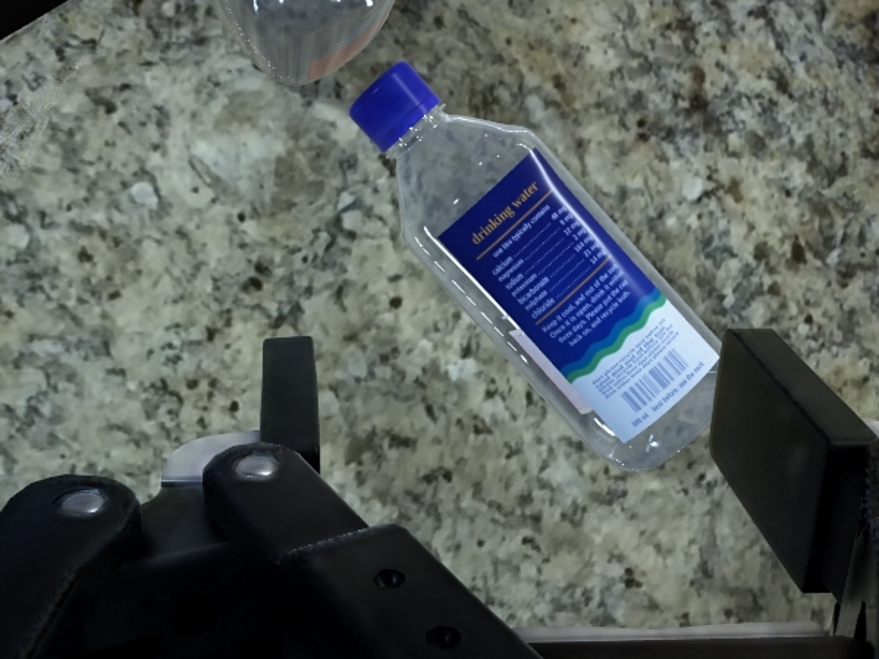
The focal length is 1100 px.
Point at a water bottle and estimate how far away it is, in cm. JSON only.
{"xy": [526, 234], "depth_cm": 40.1}
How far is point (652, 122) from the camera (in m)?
0.463
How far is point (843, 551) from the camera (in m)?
0.129
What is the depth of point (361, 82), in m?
0.459
